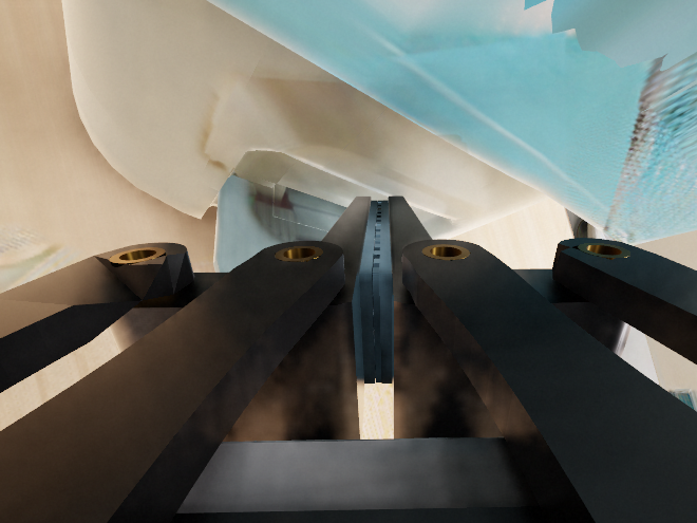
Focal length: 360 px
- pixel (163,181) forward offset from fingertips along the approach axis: 0.01 m
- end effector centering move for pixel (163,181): 0.07 m left / 0.02 m up
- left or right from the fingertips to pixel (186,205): left
